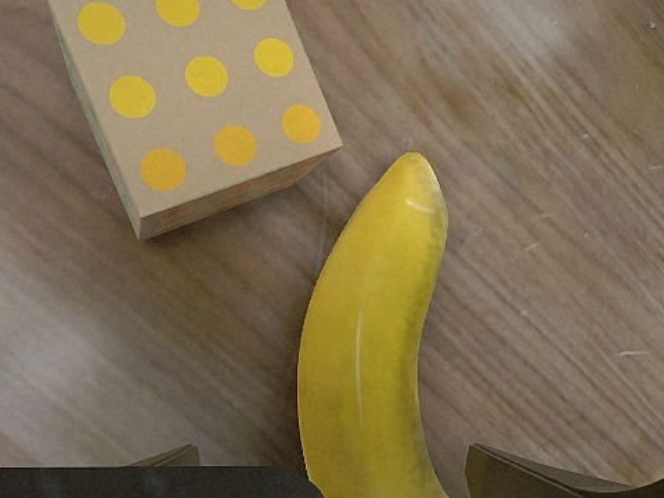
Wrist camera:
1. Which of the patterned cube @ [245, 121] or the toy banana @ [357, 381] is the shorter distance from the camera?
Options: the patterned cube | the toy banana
the patterned cube
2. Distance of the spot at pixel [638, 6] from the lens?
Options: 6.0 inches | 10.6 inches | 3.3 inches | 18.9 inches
10.6 inches
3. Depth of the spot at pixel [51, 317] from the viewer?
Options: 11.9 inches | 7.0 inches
7.0 inches
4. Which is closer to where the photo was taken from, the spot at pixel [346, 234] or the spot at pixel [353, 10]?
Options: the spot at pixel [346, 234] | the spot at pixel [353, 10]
the spot at pixel [346, 234]
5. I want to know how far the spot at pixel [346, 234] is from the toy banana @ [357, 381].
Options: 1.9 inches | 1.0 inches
1.9 inches
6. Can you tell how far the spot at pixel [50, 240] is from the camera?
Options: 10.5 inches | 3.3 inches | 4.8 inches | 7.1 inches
7.1 inches
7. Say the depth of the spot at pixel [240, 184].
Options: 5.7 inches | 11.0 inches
5.7 inches
